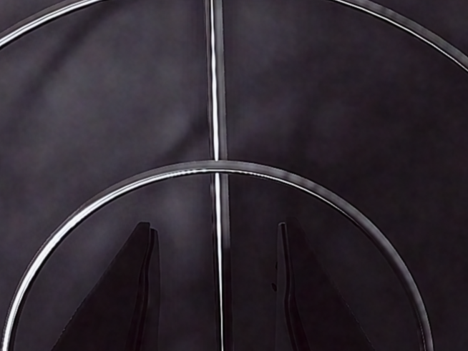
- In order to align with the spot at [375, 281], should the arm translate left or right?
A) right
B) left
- A)
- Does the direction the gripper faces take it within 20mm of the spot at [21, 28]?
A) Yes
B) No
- B)
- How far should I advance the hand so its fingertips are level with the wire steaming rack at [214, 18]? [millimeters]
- 10mm
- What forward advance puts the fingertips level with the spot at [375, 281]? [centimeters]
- 1.2cm
